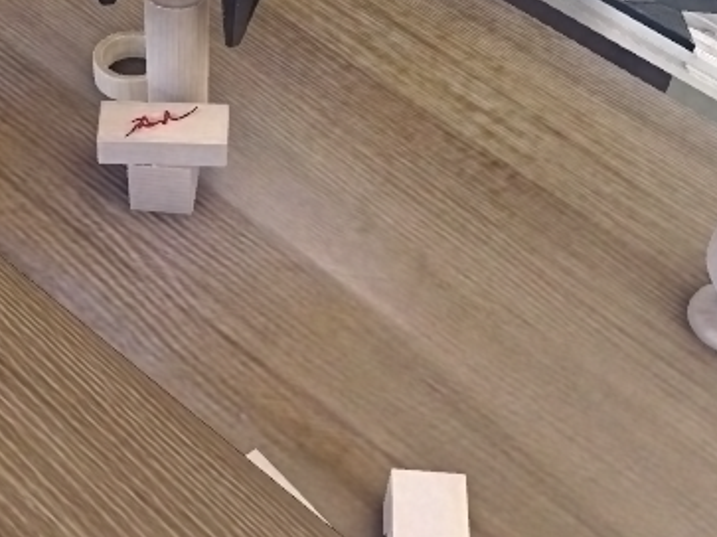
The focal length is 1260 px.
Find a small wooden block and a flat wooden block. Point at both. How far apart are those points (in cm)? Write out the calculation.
Small wooden block: pixel (174, 196), depth: about 60.9 cm
Flat wooden block: pixel (125, 125), depth: about 58.9 cm
Gap across the image: about 3.8 cm
Depth gap = 60.9 - 58.9 = 2.0 cm
Distance = sqrt(gap across the image^2 + depth gap^2) = sqrt(3.8^2 + 2.0^2) = 4.3 cm
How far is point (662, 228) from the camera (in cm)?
62.3
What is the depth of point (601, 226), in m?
0.622
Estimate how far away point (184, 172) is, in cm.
59.6
